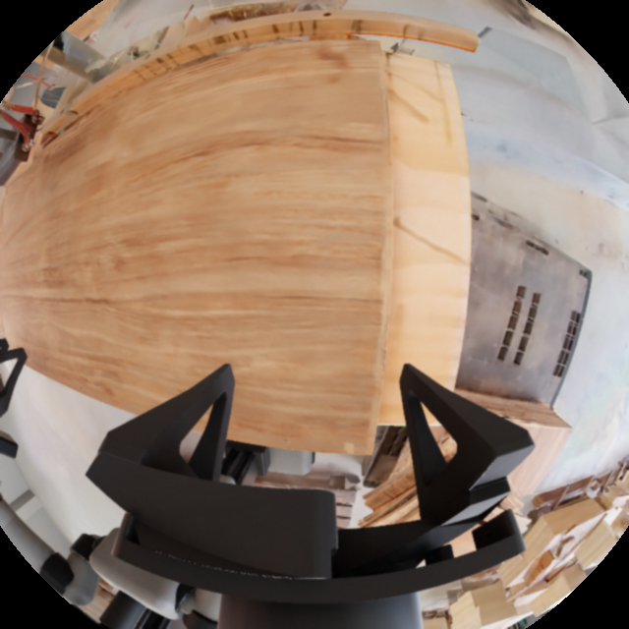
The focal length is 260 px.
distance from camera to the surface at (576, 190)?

74.0 cm

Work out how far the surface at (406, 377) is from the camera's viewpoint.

12.3 cm

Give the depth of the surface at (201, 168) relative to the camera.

15.6 cm

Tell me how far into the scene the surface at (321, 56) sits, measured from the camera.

13.1 cm

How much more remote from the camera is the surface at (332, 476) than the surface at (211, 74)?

97.3 cm

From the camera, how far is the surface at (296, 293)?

16.4 cm

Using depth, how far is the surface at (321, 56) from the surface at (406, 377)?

23.4 cm

